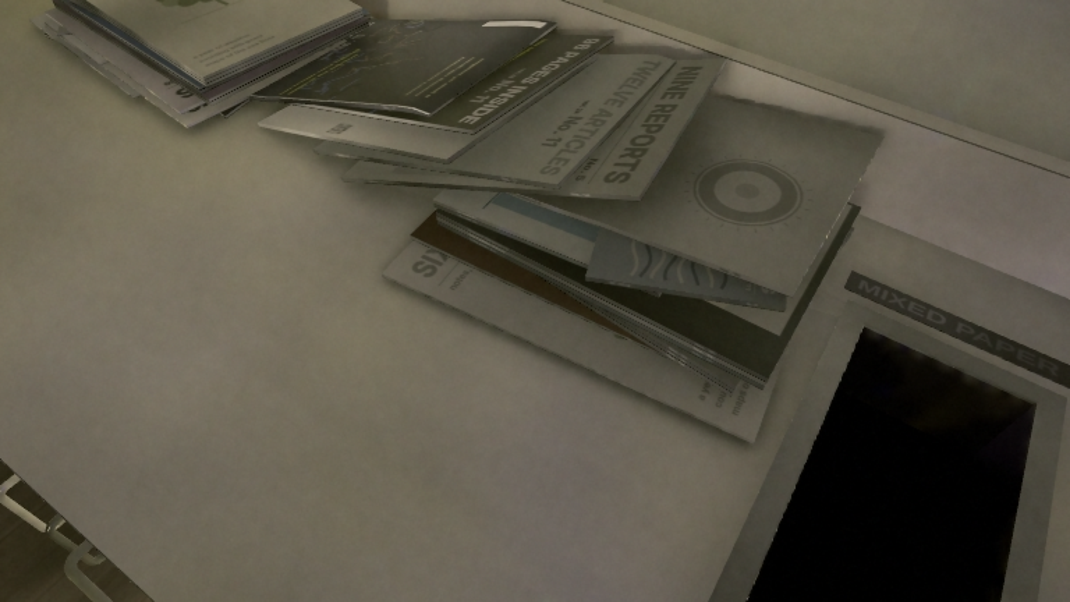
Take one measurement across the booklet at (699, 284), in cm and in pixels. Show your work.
Real span: about 13.7 cm
Edges: (592, 253), (785, 309)
Span in pixels = sqrt((785 - 592)^2 + (309 - 253)^2) = 201 px
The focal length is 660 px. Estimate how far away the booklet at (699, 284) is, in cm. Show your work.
Depth = focal length * real span / span in pixels = 660 * 13.7 / 201 = 45.0 cm
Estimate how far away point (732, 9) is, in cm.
57.9
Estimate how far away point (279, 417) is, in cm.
45.2
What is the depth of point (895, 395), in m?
0.554
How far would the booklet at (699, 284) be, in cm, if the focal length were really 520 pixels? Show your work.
Depth = focal length * real span / span in pixels = 520 * 13.7 / 201 = 35.4 cm
